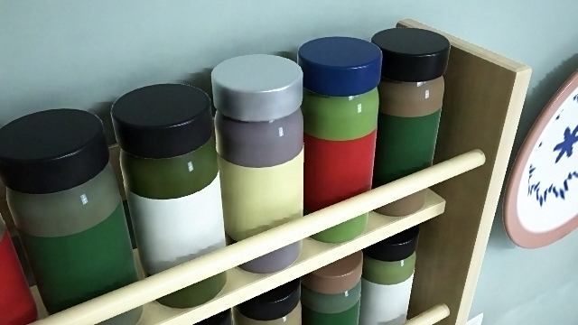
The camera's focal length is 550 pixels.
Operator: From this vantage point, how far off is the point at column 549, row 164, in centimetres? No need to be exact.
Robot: 53 centimetres
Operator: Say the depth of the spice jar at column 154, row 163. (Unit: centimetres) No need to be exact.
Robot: 23 centimetres
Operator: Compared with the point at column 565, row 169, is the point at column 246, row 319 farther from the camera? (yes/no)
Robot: no
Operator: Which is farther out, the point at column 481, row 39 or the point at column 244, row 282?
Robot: the point at column 481, row 39
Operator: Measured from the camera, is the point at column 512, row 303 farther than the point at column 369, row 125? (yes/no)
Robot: yes
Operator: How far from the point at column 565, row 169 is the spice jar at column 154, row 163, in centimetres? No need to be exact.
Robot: 46 centimetres
